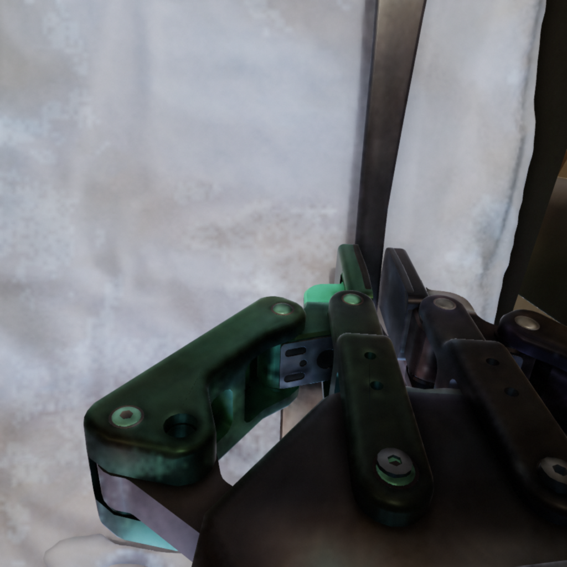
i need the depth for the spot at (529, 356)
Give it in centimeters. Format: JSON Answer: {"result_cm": 12.0}
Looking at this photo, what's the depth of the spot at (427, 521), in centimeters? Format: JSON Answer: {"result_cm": 7.1}
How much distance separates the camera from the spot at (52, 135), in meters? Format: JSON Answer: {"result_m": 0.181}
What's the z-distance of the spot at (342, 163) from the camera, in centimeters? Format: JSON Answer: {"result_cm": 19.1}
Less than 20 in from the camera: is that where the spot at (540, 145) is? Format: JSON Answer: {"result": true}
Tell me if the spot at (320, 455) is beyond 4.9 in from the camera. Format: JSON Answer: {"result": false}
